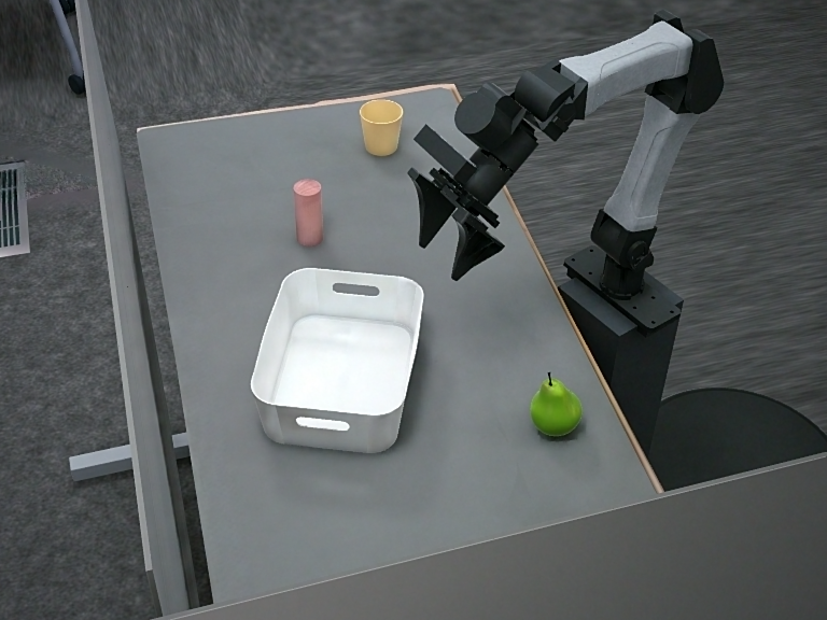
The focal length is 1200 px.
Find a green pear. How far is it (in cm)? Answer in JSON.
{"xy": [546, 406], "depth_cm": 162.7}
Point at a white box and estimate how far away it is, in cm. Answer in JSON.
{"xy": [305, 356], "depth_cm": 177.1}
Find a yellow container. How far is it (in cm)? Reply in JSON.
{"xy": [388, 118], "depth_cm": 216.4}
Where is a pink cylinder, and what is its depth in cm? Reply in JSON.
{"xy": [304, 213], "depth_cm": 191.5}
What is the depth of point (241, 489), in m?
1.590
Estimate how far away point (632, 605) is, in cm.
108.8
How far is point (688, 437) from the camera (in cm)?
243.1
